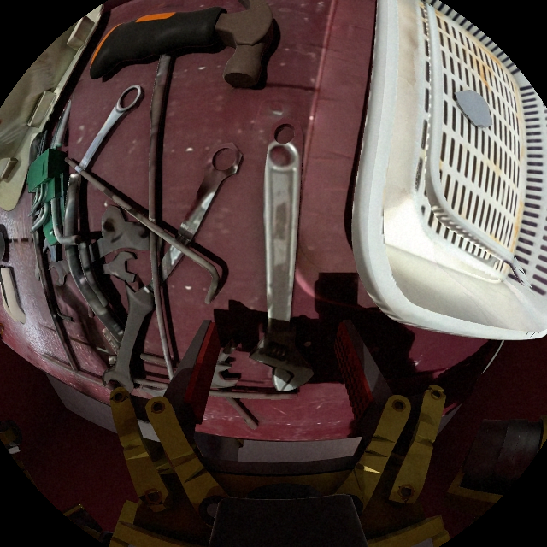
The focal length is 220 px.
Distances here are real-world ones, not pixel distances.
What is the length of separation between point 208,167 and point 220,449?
57.3cm

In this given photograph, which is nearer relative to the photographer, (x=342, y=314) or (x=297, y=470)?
(x=297, y=470)

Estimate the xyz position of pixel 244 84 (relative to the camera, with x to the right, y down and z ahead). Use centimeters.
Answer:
(-1.9, -12.4, 10.6)

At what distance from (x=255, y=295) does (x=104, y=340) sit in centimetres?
17.3

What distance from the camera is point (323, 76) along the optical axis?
4.30 inches

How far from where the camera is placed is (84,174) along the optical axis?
11.8 cm

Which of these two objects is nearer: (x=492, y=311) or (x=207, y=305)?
(x=492, y=311)

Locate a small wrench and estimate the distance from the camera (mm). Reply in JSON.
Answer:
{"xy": [114, 270], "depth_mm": 148}

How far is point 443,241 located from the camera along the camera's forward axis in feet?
0.452

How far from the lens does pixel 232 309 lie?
16.2 centimetres

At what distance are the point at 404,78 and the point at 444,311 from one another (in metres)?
0.171

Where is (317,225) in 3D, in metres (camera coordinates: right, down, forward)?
(0.029, -0.032, 0.143)

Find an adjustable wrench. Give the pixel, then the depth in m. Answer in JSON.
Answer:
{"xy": [297, 367], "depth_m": 0.169}

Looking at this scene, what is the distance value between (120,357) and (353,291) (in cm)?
20.4

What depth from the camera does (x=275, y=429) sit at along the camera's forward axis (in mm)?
209

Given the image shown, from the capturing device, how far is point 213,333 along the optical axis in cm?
11.7

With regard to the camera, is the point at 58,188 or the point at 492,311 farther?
the point at 58,188

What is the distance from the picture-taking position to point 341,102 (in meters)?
0.116

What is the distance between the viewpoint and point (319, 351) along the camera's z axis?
0.173 metres
